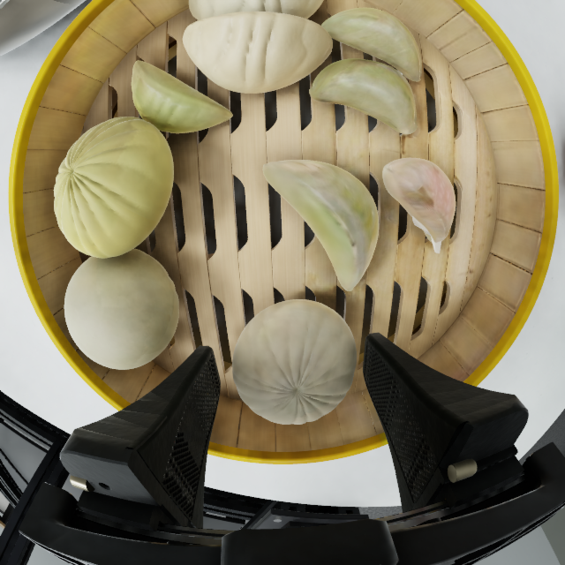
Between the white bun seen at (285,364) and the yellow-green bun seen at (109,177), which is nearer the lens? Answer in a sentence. I'd say the yellow-green bun.
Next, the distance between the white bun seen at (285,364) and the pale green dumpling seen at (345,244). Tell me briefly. Close to 0.045 m.
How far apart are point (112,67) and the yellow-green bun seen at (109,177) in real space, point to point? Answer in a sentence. I get 0.067 m.
